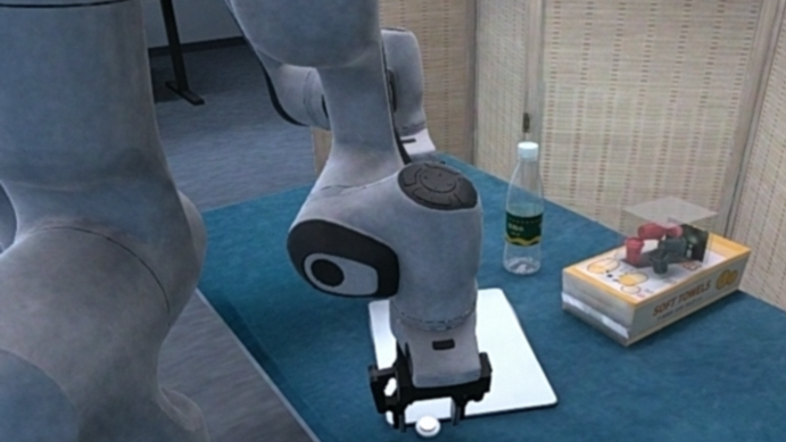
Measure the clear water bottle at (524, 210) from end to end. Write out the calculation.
Real size ≈ 19.5 cm
Endpoints: (521, 273), (527, 159)
Size in the image = √((527 − 521)² + (273 − 159)²) = 114 px
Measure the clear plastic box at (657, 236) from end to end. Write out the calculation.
Real size ≈ 14.0 cm
Endpoints: (618, 227), (710, 248)
Size in the image = √((710 − 618)² + (248 − 227)²) = 94 px
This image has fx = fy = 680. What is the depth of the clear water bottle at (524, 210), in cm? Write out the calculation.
Distance from the camera = focal length × real size ÷ size in the image = 680 × 19.5 ÷ 114 = 116.3 cm
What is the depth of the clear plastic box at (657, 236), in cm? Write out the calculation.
Distance from the camera = focal length × real size ÷ size in the image = 680 × 14.0 ÷ 94 = 101.3 cm
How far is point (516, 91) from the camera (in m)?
1.686
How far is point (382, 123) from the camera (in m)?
0.651
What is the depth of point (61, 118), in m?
0.342
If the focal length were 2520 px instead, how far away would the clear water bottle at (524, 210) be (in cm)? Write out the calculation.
Distance from the camera = focal length × real size ÷ size in the image = 2520 × 19.5 ÷ 114 = 431.1 cm
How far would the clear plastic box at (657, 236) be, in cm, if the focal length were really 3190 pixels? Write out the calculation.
Distance from the camera = focal length × real size ÷ size in the image = 3190 × 14.0 ÷ 94 = 475.1 cm
